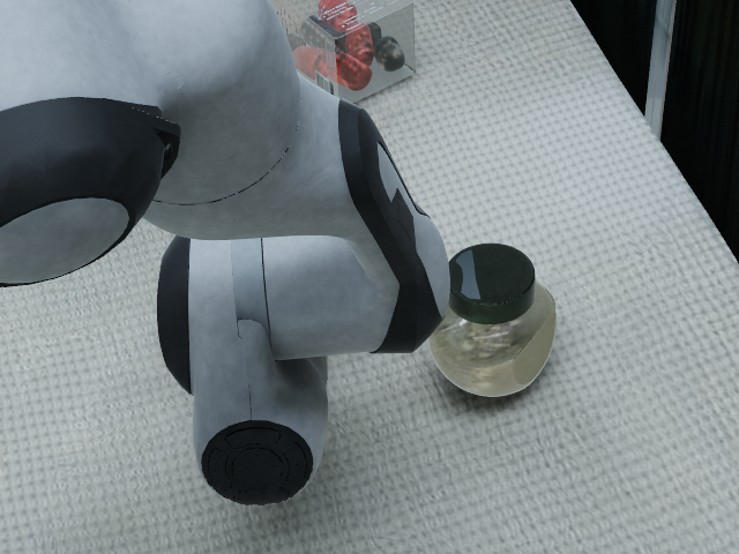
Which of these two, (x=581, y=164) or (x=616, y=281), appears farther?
(x=581, y=164)

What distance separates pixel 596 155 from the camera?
1518 mm

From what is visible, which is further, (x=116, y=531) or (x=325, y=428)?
(x=116, y=531)

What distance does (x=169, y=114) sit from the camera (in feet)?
2.661

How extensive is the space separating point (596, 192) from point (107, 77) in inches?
31.03

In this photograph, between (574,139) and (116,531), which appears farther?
(574,139)

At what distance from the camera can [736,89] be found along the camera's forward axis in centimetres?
203.7

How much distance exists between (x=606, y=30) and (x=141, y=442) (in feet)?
3.408

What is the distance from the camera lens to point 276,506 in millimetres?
1270

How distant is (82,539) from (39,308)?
0.779ft

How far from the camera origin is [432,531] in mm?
1246

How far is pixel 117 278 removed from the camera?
4.747 feet

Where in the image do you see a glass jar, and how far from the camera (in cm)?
(513,357), 127.9 cm

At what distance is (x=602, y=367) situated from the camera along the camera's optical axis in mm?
1343

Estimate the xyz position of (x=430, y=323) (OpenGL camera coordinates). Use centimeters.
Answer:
(3.8, -2.9, -112.7)

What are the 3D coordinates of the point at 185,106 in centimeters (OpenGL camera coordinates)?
(-8.3, 7.6, -81.4)

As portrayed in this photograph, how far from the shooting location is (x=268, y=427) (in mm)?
1104

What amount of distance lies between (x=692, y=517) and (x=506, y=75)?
1.667 feet
